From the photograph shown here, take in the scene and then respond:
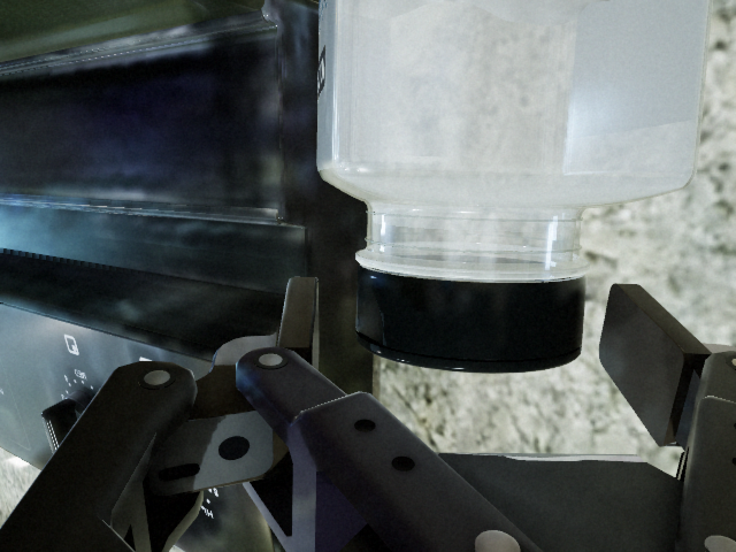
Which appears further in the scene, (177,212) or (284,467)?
(177,212)

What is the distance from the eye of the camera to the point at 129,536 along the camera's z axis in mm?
90

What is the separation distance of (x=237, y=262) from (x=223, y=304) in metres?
0.023

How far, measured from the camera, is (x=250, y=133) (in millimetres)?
292

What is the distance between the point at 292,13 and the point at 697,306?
0.204 meters

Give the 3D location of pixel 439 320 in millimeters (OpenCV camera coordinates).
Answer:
(15, 9, 137)

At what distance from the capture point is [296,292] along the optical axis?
0.146m

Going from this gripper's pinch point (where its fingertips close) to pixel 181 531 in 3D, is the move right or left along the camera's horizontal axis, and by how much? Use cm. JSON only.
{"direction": "left", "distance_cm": 5.5}

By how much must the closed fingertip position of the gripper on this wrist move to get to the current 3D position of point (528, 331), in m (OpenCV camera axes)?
(0.010, 0.004, -0.032)

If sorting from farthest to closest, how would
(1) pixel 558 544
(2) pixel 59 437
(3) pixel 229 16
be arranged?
(2) pixel 59 437 > (3) pixel 229 16 > (1) pixel 558 544

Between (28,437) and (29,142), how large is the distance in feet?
0.669

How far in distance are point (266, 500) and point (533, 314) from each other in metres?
0.065

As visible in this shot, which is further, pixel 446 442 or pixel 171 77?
pixel 446 442

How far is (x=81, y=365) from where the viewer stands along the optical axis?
0.369 meters

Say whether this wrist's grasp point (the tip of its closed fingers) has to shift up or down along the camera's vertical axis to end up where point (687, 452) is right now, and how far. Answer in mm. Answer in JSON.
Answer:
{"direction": "down", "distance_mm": 19}

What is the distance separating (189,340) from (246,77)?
0.120 m

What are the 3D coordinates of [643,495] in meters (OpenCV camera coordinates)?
(0.037, 0.030, 0.090)

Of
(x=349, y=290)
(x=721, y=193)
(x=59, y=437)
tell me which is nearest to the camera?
(x=721, y=193)

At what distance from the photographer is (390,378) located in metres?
0.360

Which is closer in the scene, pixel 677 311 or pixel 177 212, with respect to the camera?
pixel 677 311

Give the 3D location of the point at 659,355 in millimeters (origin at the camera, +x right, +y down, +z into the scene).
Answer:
(59, 16, 135)

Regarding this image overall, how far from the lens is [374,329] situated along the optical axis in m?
0.151

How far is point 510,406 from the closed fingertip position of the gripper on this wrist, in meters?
0.164

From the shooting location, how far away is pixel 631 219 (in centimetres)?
27.5

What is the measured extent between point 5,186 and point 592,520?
458mm

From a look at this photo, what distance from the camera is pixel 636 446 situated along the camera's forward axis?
0.927 feet

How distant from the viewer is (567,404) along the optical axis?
300 mm
